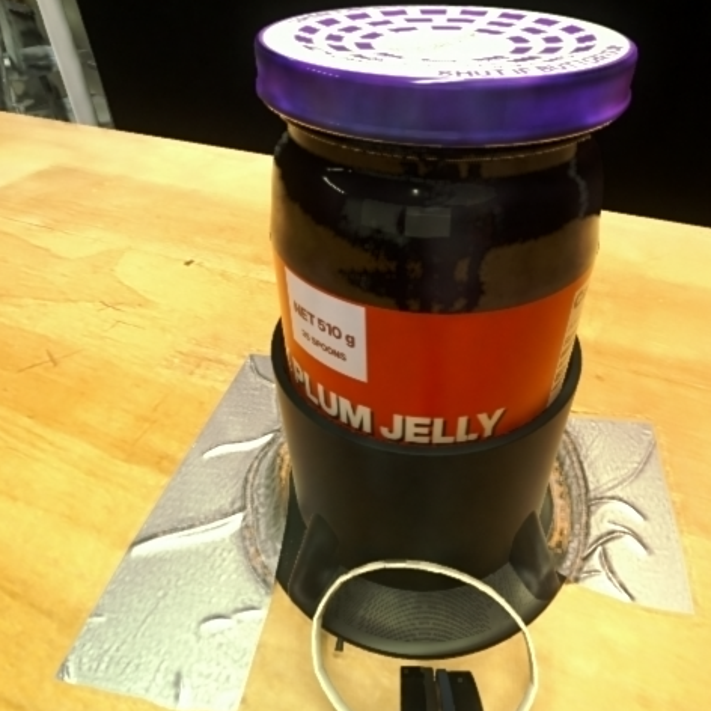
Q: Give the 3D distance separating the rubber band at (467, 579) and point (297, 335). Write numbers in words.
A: Seven centimetres.
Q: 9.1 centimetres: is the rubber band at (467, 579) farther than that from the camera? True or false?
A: True.
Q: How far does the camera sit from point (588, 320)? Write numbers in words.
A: Twenty-four centimetres.
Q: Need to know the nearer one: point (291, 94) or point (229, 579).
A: Point (291, 94).
